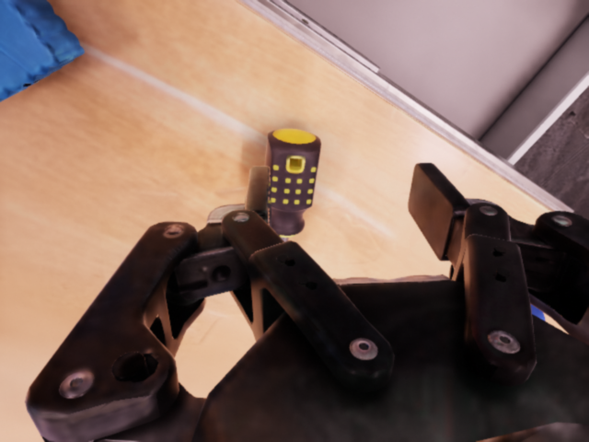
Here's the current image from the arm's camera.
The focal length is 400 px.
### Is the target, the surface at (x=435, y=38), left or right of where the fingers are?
The surface at (x=435, y=38)? right.

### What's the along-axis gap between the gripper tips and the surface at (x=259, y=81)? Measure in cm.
7.1 centimetres in the pointing direction.

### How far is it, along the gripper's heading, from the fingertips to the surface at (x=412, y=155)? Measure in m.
Close to 0.074 metres.

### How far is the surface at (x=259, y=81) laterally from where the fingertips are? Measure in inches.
Just about 1.3 inches left.

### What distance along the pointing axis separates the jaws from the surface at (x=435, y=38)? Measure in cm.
28.5 centimetres.

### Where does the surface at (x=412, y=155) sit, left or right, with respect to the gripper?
Hmm, right.

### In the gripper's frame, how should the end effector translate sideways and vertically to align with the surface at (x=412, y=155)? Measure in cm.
It's 5.8 centimetres right and 1.8 centimetres down in the gripper's frame.

